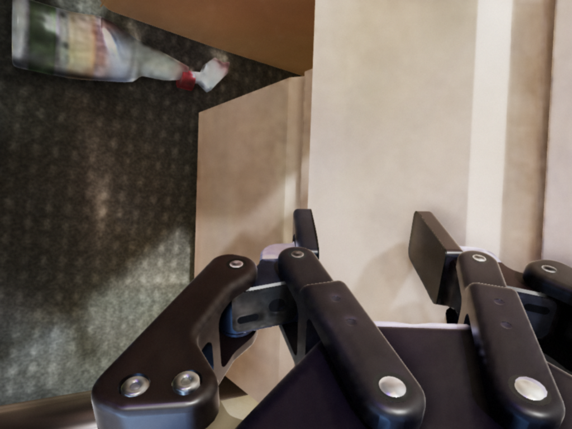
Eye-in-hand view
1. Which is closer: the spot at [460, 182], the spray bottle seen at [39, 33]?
the spot at [460, 182]
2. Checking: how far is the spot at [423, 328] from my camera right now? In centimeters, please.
about 9.9 cm
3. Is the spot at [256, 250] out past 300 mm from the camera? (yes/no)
yes
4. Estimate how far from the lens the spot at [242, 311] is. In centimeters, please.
about 12.0 cm
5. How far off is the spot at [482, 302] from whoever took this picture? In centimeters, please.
about 9.8 cm
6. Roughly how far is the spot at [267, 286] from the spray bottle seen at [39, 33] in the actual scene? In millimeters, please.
about 606 mm
